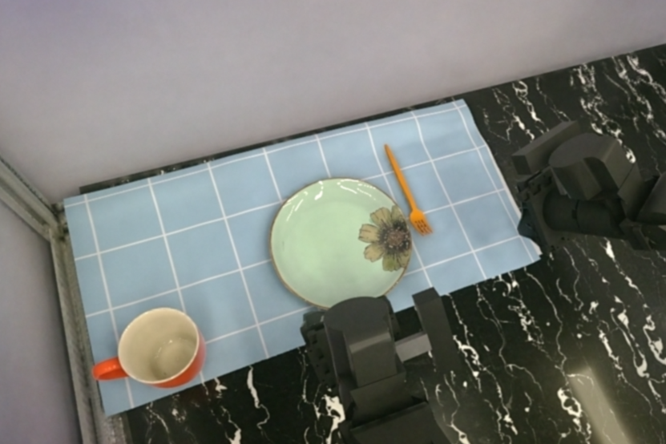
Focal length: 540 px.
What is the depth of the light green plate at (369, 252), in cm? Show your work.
Actual size ≈ 19.9 cm
Opposite edges: (270, 257), (407, 223)
Size in pixels = √((407 − 270)² + (257 − 223)²) = 141 px
Distance = focal length × actual size ÷ size in pixels = 540 × 19.9 ÷ 141 = 76.2 cm
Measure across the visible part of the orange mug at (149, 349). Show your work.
Actual size ≈ 8.1 cm
Opposite edges: (146, 383), (155, 308)
Size in pixels = √((155 − 146)² + (383 − 308)²) = 76 px
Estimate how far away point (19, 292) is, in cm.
65.8
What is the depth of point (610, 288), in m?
0.830
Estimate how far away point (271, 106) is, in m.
0.790
